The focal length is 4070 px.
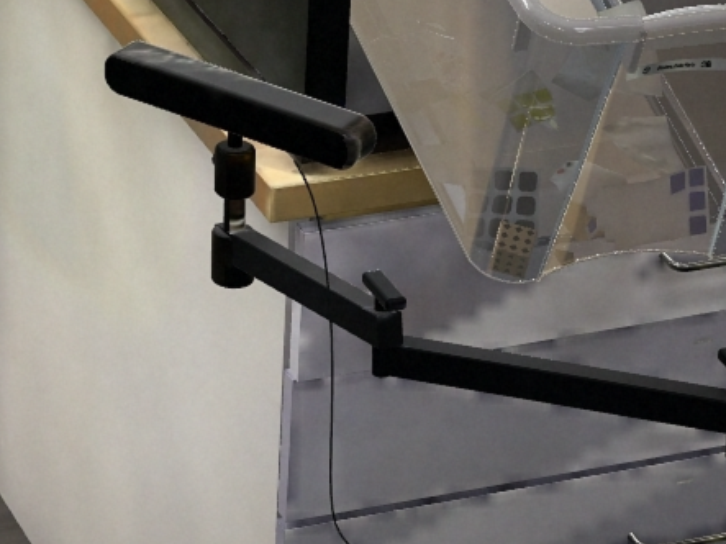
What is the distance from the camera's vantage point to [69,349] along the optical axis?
3.93m

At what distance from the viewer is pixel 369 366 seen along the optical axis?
3375 mm

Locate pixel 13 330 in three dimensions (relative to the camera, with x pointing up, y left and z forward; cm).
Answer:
(-5.9, 35.2, 410.0)

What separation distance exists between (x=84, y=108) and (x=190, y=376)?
1.044ft

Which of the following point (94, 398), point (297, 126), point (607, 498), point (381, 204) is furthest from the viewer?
point (94, 398)

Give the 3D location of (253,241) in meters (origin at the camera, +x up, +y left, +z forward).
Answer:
(0.020, 0.072, 2.676)

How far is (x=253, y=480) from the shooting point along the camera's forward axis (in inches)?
137.43

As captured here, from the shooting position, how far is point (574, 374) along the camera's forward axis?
252.1 centimetres

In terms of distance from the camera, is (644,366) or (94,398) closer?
(644,366)

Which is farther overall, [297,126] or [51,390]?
[51,390]

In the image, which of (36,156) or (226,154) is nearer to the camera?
(226,154)

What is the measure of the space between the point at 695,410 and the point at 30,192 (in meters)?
1.58

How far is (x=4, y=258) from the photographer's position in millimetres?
4096

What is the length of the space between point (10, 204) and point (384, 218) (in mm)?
818

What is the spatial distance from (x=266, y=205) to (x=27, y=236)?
0.78 m

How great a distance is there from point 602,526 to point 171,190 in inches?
18.87

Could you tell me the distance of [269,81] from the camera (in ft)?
10.90

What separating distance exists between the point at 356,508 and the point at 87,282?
510 mm

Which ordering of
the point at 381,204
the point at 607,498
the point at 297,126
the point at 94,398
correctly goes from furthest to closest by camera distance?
the point at 94,398 → the point at 607,498 → the point at 381,204 → the point at 297,126

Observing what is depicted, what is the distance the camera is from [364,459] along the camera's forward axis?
3.43 m

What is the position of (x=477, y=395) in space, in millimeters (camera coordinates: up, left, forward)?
(-105, -97, 3442)

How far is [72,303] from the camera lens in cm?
390.1

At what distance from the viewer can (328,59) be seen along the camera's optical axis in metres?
3.25
